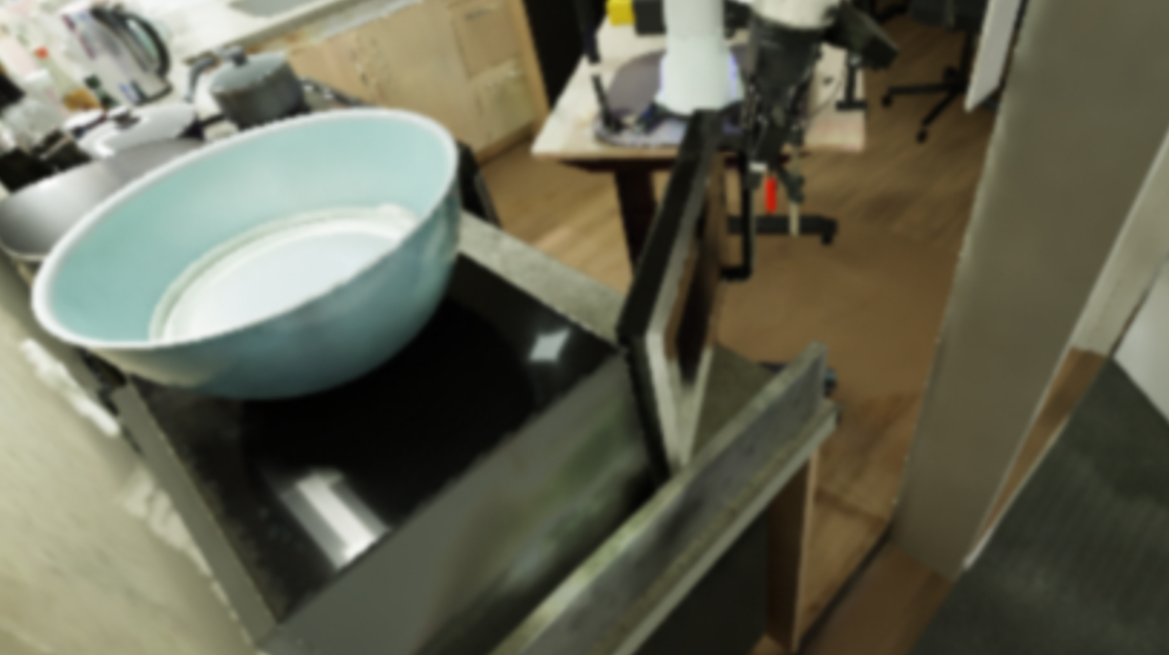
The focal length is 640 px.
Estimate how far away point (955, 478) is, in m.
1.276
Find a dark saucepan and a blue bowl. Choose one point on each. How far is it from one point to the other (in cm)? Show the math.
Dark saucepan: pixel (282, 99), depth ≈ 144.7 cm
Blue bowl: pixel (394, 162), depth ≈ 56.9 cm
Difference across the image ≈ 76.3 cm
Depth difference = 144.7 - 56.9 = 87.8 cm
Straight-line distance = sqrt(difference across the image^2 + depth difference^2) = sqrt(76.3^2 + 87.8^2) = 116.3 cm
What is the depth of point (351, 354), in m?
0.433
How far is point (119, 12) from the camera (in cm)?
171.7
